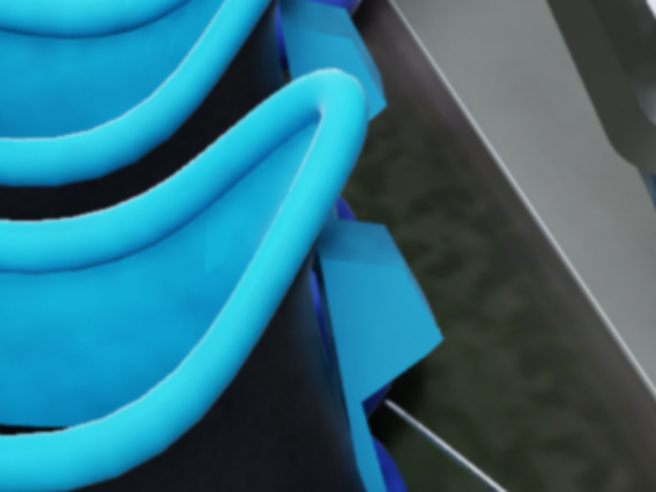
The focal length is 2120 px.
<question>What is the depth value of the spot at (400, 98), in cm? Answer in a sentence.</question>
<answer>The photo places the spot at (400, 98) at a depth of 57.1 cm.</answer>
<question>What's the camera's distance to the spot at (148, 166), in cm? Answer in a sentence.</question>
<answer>Judging by eye, the spot at (148, 166) is 39.8 cm from the camera.</answer>
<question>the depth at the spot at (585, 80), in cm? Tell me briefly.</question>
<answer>The depth at the spot at (585, 80) is 29.2 cm.</answer>
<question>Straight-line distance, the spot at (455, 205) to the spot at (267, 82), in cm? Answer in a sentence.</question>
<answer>The segment joining the spot at (455, 205) and the spot at (267, 82) has a length of 12.2 cm.</answer>
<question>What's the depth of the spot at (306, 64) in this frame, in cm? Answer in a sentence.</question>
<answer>From the viewpoint of this photo, the spot at (306, 64) is 41.5 cm away.</answer>
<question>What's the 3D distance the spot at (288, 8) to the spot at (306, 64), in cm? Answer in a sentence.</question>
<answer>The estimated distance from the spot at (306, 64) to the spot at (288, 8) is 1.2 cm.</answer>
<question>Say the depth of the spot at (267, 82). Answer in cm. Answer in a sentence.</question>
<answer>The distance between the lens and the spot at (267, 82) is 40.9 cm.</answer>
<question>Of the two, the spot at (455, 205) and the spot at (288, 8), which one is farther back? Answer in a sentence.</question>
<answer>Of the spot at (455, 205) and the spot at (288, 8), the one with the larger depth is the spot at (455, 205).</answer>
